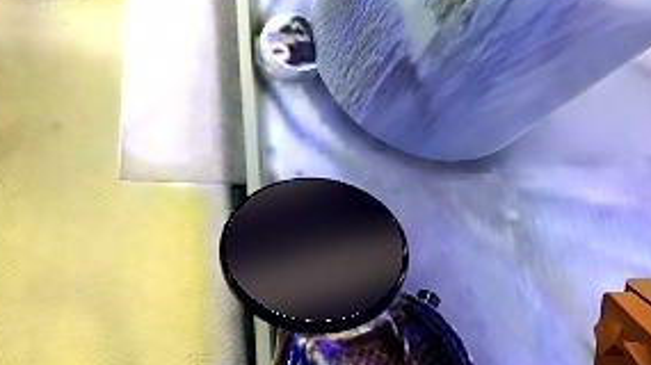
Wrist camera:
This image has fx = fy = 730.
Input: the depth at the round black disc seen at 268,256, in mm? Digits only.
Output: 169
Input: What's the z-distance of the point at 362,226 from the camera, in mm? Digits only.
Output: 177
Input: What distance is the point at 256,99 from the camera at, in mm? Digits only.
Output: 197
